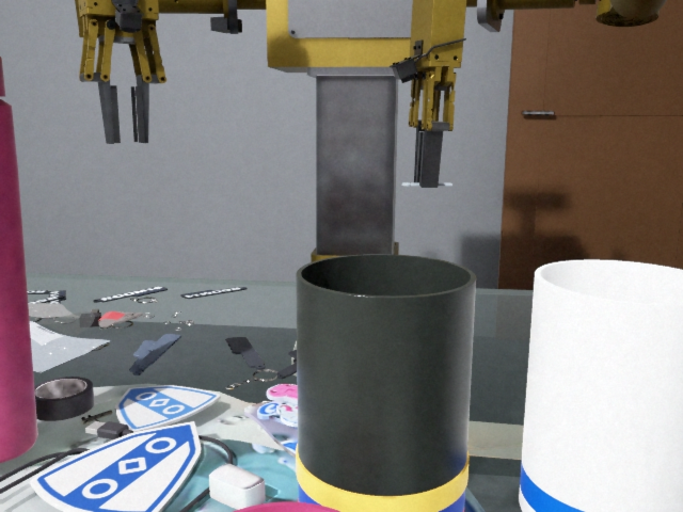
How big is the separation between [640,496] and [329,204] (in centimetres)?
88.3

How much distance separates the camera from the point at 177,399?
0.56 m

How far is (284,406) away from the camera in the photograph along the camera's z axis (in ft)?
1.67

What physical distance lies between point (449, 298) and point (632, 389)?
0.11 meters

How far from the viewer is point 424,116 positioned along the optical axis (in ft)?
2.58

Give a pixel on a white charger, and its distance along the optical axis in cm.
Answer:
[241, 484], 40.0 cm

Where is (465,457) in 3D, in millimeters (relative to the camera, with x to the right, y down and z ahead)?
(73, 117, 377)

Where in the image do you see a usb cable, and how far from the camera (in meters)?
(95, 428), 0.496 meters

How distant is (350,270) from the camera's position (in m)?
0.42

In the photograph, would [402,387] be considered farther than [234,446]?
No

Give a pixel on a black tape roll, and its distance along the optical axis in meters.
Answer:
(70, 398), 0.522 meters

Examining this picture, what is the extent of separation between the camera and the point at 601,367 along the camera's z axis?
1.115ft

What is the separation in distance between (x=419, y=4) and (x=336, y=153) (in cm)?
40.9

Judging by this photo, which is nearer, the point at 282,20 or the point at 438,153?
the point at 438,153

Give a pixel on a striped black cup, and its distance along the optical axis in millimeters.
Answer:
(414, 403), 337 millimeters

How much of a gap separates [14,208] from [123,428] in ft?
0.59

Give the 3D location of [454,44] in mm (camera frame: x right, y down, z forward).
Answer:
(131, -247, 752)

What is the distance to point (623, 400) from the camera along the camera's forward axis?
1.109 ft

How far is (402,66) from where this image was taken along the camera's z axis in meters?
0.78

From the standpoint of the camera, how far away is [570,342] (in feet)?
1.15

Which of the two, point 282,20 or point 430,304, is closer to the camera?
point 430,304
